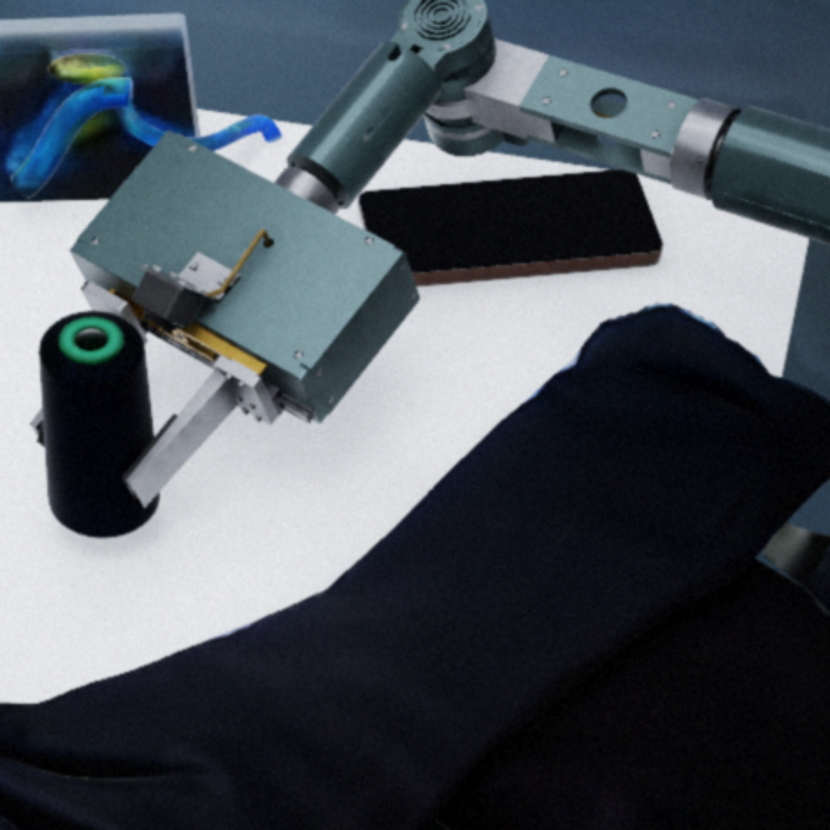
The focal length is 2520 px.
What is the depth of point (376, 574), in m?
1.207
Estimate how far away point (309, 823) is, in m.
1.035
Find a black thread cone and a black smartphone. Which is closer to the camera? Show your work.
Black thread cone: pixel (85, 430), depth ≈ 117.5 cm
Black smartphone: pixel (574, 239), depth ≈ 138.3 cm
Comparison: 117.5 < 138.3
Answer: black thread cone
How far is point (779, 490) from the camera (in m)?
1.230
